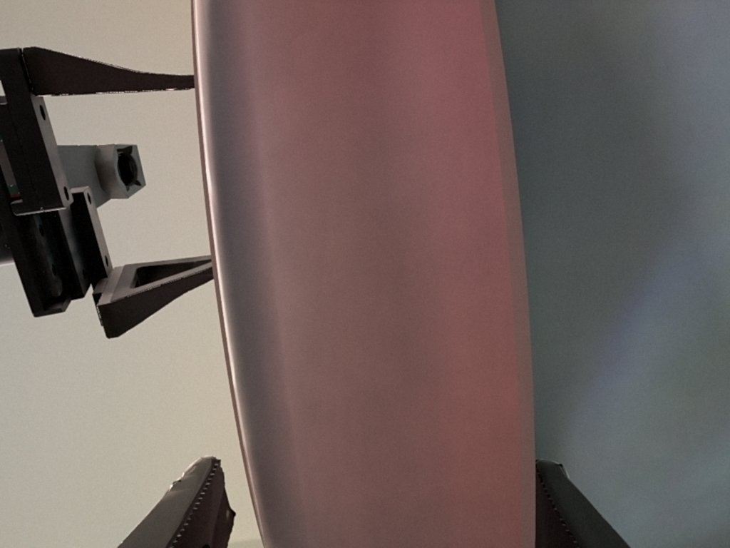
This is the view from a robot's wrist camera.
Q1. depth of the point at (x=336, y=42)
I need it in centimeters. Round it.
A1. The point at (x=336, y=42) lies at roughly 5cm from the camera.

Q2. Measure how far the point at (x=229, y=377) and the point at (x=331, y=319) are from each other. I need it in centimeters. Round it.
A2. The real-world distance between the point at (x=229, y=377) and the point at (x=331, y=319) is approximately 3cm.

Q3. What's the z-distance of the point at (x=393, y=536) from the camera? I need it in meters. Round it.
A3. The point at (x=393, y=536) sits 0.06m from the camera.

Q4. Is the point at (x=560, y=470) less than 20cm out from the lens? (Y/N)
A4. Y

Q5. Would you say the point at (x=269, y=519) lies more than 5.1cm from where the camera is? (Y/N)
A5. Y

